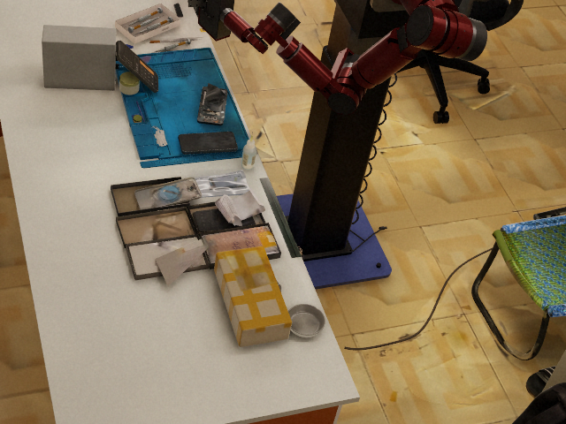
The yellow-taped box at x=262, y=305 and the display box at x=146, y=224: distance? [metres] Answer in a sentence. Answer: The yellow-taped box at x=262, y=305 and the display box at x=146, y=224 are 0.39 metres apart.
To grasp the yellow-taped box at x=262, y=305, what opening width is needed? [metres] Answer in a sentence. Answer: The width across the yellow-taped box at x=262, y=305 works out to 0.12 metres.
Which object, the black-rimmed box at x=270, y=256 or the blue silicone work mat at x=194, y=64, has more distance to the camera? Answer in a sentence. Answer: Out of the black-rimmed box at x=270, y=256 and the blue silicone work mat at x=194, y=64, the one further from the camera is the blue silicone work mat.
